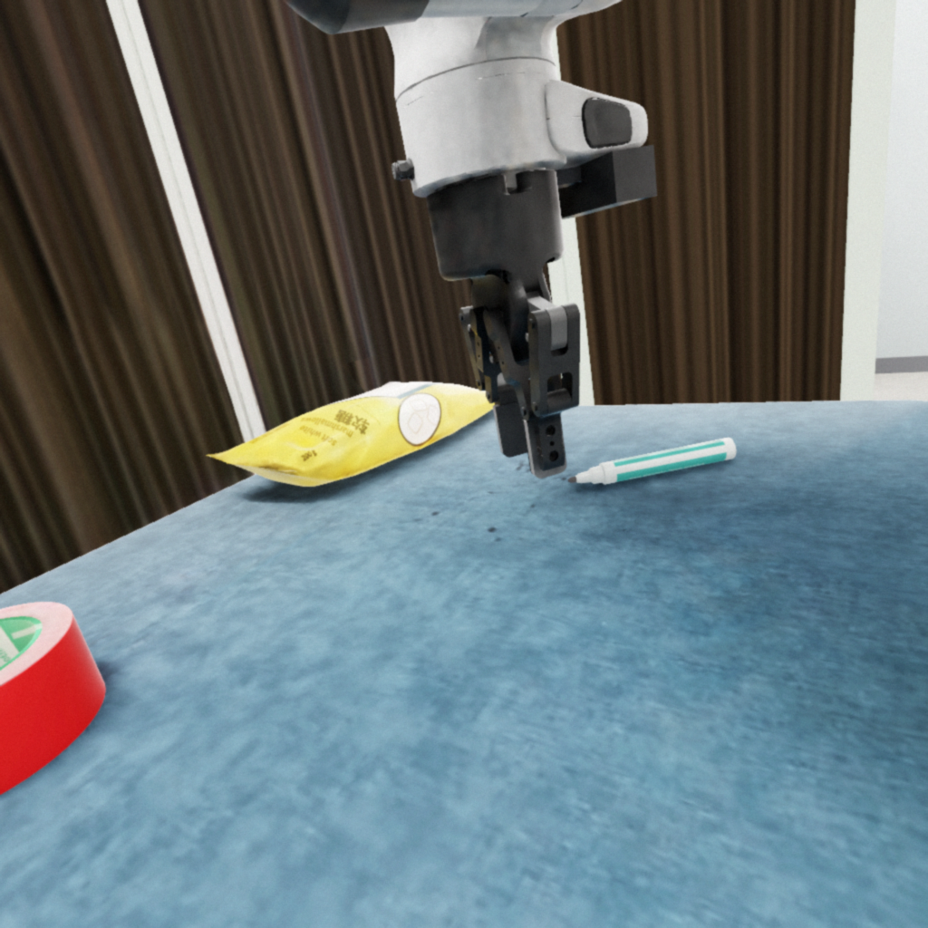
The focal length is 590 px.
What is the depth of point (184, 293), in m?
0.76
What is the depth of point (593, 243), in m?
1.19
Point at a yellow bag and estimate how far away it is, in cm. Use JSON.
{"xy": [302, 440], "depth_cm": 50.8}
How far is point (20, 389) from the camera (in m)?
0.58
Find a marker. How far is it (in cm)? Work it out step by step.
Pixel: (666, 464)
Edge pixels: (568, 480), (735, 446)
Span in pixels = √((735 - 568)² + (480 - 446)²) = 170 px
Physical span ≈ 13.1 cm
Depth = focal length · physical span / span in pixels = 590 · 13.1 / 170 = 45.5 cm
